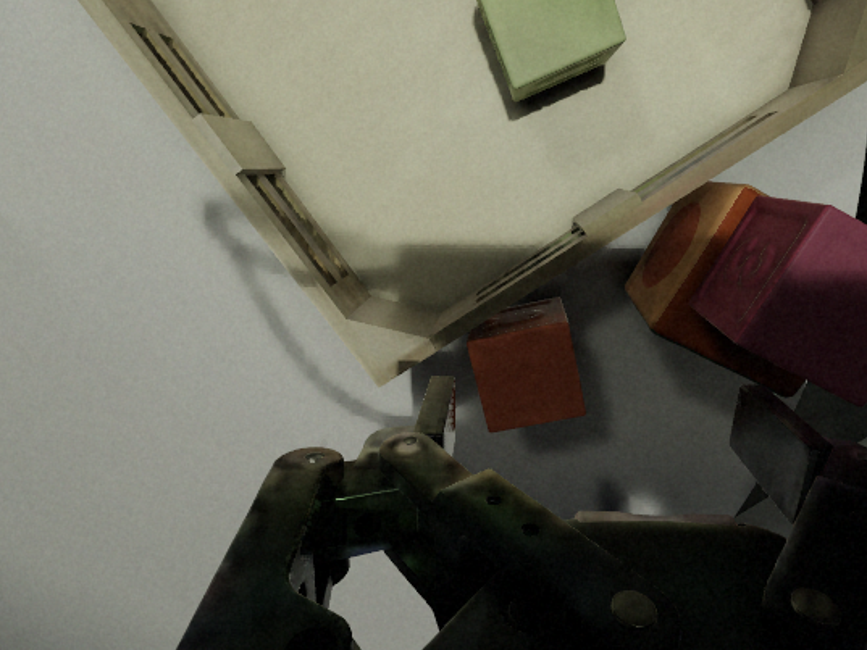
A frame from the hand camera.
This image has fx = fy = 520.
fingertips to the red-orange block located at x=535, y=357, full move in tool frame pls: 1.1cm left, 2.6cm down, 9.4cm forward
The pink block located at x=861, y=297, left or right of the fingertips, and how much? 9.0cm right
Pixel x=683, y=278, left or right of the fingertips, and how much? 5.1cm right
